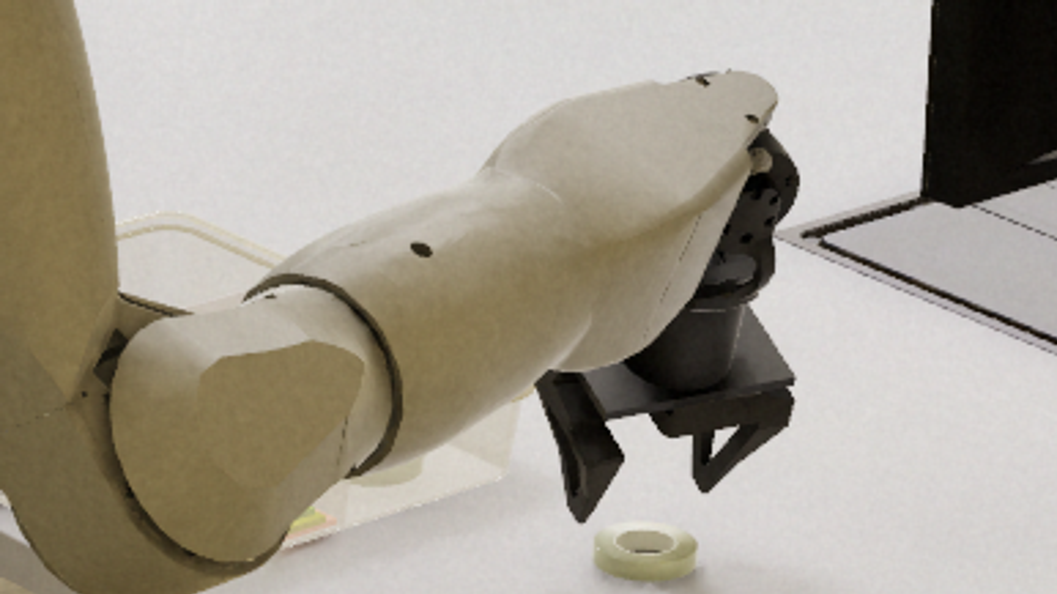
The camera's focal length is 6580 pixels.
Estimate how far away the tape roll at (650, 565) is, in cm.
325.9
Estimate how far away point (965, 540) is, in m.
3.309
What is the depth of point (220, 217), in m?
3.661
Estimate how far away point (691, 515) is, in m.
3.317
